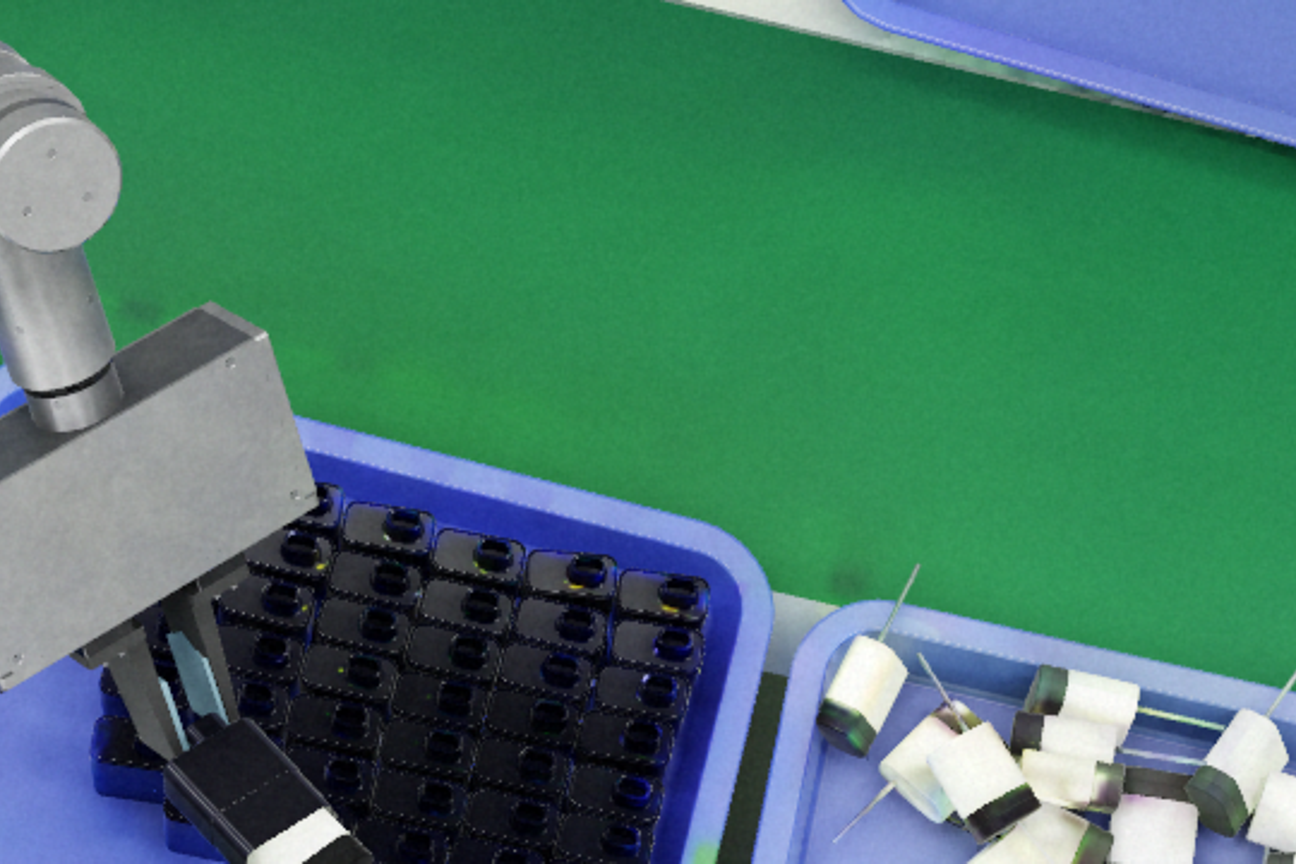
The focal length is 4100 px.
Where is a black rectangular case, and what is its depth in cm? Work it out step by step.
Location: (248, 790)
Endpoints: (196, 827), (281, 751)
Apparent span = sqrt((281 - 196)**2 + (827 - 751)**2) = 114 px
Physical span ~ 4.5 cm
Depth = focal length * physical span / apparent span = 4100 * 4.5 / 114 = 161.8 cm
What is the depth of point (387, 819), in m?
1.88
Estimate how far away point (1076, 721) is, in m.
1.94
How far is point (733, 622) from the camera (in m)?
1.96
